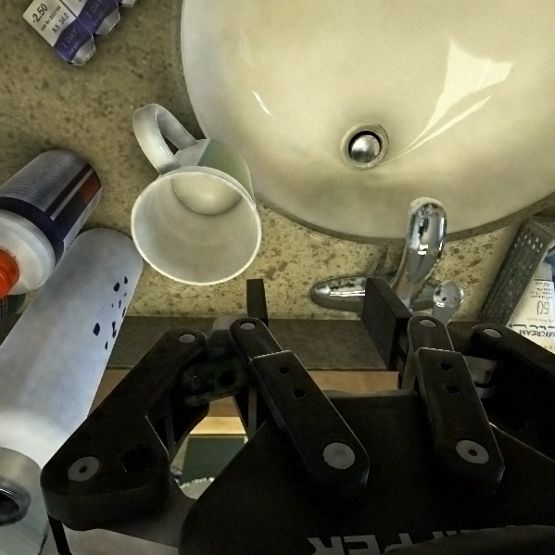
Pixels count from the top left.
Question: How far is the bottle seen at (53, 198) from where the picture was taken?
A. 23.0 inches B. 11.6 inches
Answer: B

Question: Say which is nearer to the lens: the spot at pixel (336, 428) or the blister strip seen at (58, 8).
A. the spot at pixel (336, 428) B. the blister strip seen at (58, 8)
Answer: A

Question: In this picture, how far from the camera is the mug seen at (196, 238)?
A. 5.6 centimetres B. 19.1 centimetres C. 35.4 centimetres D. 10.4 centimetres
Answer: C

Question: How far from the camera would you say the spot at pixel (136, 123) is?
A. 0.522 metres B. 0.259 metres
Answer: B

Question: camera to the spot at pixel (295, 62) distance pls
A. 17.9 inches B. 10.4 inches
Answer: A

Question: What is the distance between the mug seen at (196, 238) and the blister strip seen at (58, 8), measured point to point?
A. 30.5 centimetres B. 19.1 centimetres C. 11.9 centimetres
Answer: B

